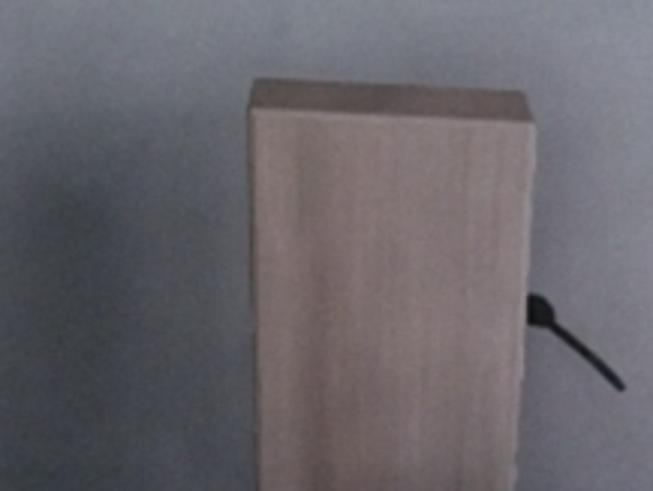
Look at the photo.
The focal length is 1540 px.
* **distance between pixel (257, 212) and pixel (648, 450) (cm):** 5.9
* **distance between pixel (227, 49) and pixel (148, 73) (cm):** 0.7
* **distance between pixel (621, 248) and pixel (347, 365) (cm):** 4.1
